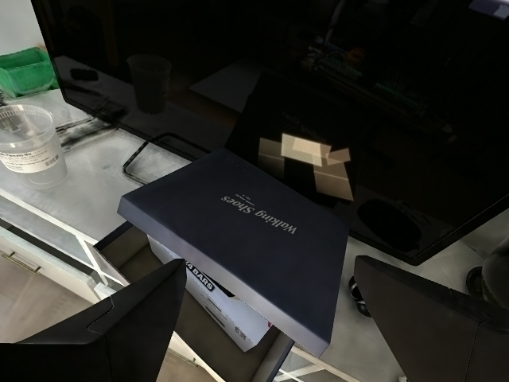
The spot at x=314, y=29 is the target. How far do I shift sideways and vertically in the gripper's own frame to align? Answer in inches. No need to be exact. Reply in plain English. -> Go 4 in right and 8 in up.
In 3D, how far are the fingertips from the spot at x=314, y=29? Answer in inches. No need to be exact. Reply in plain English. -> Estimated at 15 in.
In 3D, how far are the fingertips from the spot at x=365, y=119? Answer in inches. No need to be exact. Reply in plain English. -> Estimated at 15 in.
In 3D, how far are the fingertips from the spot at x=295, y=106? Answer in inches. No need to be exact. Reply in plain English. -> Estimated at 15 in.
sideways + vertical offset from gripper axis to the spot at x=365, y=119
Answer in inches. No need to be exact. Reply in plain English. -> Shift 7 in right and 3 in up.
